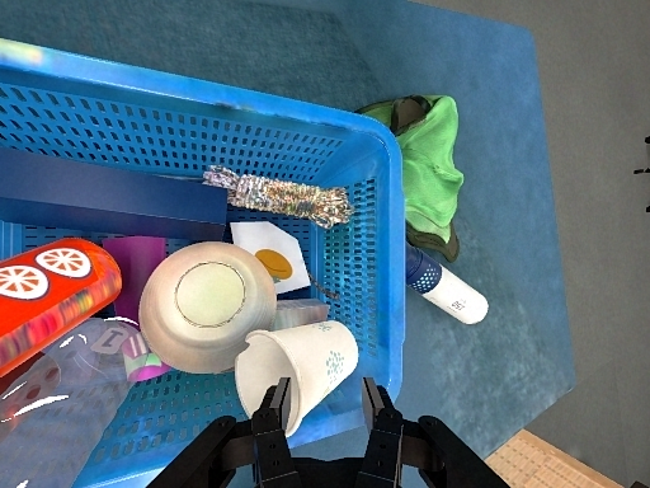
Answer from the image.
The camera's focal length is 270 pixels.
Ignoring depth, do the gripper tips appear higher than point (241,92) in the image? no
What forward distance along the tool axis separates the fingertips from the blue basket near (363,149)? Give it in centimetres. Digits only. 8.0
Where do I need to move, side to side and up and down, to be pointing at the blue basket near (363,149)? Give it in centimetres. right: 3.5, then up: 18.7
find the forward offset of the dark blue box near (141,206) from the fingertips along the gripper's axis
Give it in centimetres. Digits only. 3.0
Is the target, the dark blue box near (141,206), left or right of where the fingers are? left
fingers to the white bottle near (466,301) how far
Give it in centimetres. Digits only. 26.8
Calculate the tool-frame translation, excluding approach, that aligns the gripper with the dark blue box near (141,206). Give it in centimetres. left: 14.1, then up: 12.7
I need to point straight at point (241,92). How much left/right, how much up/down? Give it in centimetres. left: 6.0, then up: 20.6
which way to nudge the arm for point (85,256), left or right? left
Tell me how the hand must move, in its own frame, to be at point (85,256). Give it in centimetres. left: 17.5, then up: 8.9, then forward: 2.2
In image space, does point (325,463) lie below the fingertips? yes
